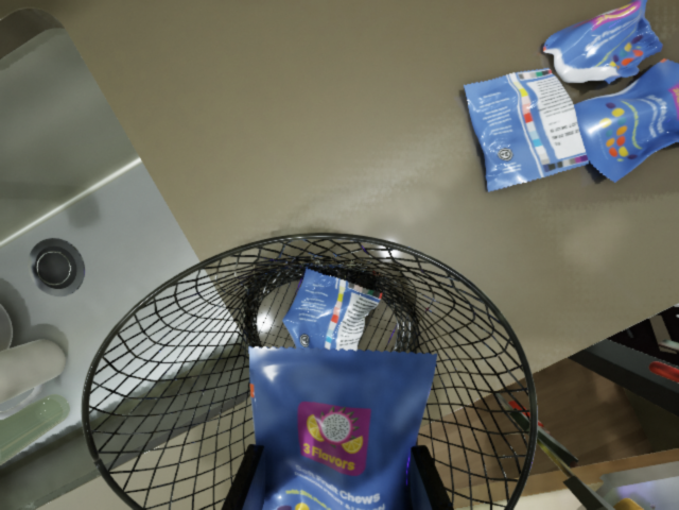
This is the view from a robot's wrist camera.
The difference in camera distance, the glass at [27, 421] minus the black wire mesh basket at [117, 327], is three hundred one millimetres.
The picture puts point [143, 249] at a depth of four hundred thirty-nine millimetres.
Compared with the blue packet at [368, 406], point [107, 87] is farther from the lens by one hundred nineteen millimetres.
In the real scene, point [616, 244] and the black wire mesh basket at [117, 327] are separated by three hundred forty-four millimetres, point to point.
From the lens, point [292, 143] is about two hundred three millimetres away.
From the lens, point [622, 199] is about one hundred ninety-nine millimetres away.
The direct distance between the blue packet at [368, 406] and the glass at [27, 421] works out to six hundred sixty-one millimetres.
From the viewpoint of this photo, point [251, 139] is two hundred four millimetres away.
